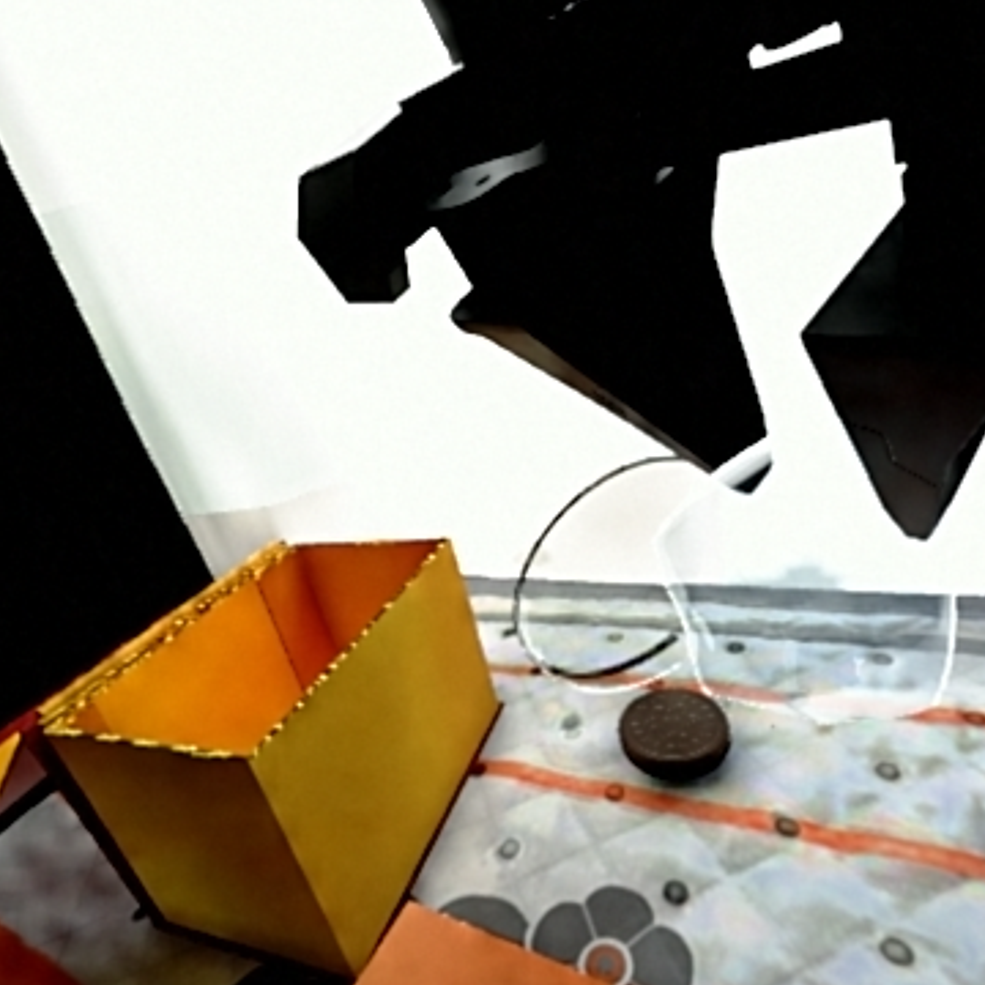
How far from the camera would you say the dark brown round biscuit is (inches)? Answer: 10.5
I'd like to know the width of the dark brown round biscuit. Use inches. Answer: 1.8
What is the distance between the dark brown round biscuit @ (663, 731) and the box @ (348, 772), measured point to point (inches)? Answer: 5.2
